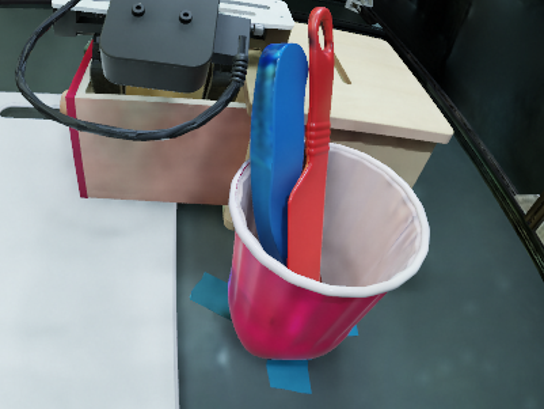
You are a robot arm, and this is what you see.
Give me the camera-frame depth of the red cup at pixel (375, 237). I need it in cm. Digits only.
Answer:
24.0
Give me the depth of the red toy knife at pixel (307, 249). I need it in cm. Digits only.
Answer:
22.5
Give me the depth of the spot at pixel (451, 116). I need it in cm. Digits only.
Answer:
51.3
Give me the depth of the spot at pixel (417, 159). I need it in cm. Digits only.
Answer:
30.2
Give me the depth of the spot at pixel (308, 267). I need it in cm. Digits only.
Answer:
23.1
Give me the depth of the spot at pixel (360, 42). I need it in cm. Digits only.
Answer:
35.6
